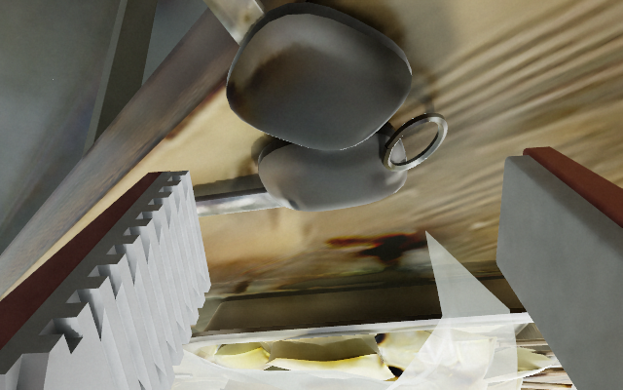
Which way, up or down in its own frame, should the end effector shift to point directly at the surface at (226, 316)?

Move the gripper down.

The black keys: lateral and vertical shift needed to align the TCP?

Move 0.6 cm left and 1.4 cm up.

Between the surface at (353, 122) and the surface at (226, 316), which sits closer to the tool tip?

The surface at (353, 122).

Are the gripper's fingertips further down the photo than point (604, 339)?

No.

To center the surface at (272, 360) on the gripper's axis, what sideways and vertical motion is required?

Move 2.3 cm left and 10.0 cm down.

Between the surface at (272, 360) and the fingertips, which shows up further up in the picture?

In the picture, the fingertips appear further up.

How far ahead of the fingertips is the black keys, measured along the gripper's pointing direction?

1.4 cm forward.

